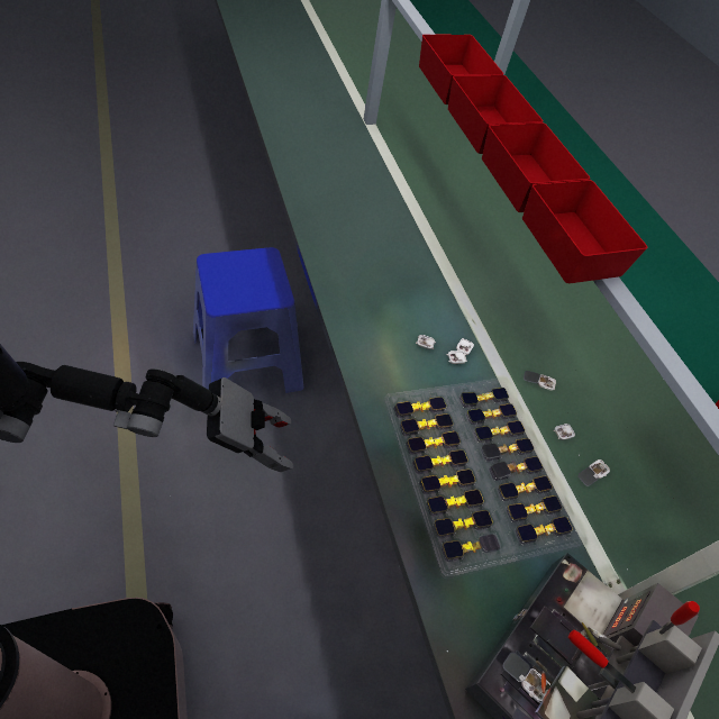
Operator: Which sits in front relative to the camera, the red parts bins located at (512, 151) or the blue stool located at (219, 306)?
Robot: The red parts bins.
Operator: How far apart, point to point, are the red parts bins located at (512, 151) and the blue stool located at (219, 306)?
Robot: 1.05 metres.
Operator: Ranking the clear plastic tray located at (494, 540) and the grey test fixture located at (575, 633) by distance from the camera, which comes out farther?
Robot: The clear plastic tray.
Operator: I'd like the distance from the camera to the white rail located at (599, 555).
Robot: 1.22 metres.
Operator: What's the camera depth reading for the spot at (120, 338)?
Robot: 2.29 metres.
Operator: I'd like the distance from the camera to the spot at (607, 397).
Robot: 1.49 metres.
Operator: What's the as-the-crow-flies distance from the clear plastic tray located at (494, 540) to the grey test fixture located at (575, 633)?
Robot: 0.42 metres.
Operator: What's the straight distance from the white rail located at (599, 555) over to the spot at (555, 255)?
Robot: 0.66 metres.
